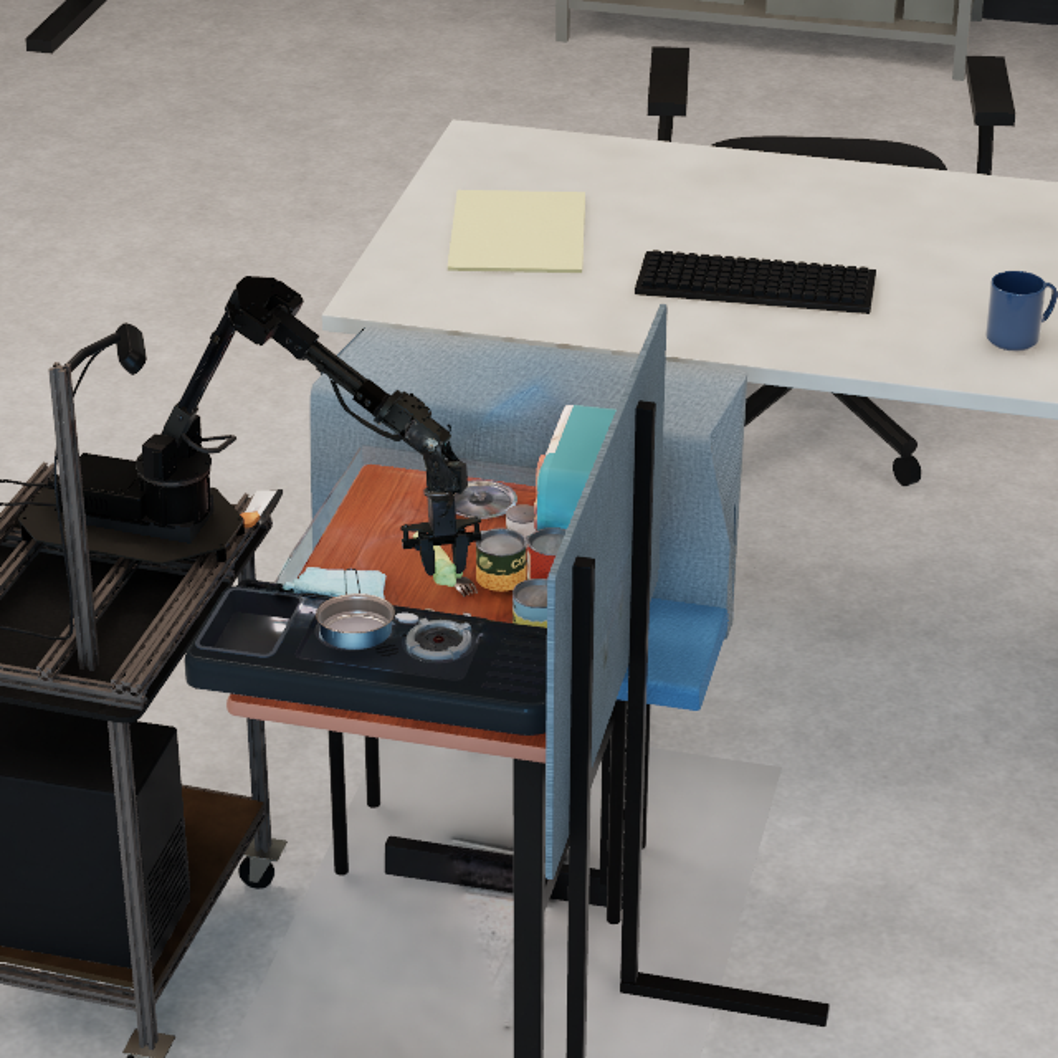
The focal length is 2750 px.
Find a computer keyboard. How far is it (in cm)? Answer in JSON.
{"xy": [683, 271], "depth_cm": 422.1}
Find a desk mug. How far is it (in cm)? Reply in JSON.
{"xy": [1005, 321], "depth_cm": 402.3}
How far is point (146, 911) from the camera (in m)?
3.609
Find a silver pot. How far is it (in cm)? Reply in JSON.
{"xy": [367, 612], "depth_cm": 341.6}
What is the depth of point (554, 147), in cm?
465.7
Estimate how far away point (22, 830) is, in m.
3.622
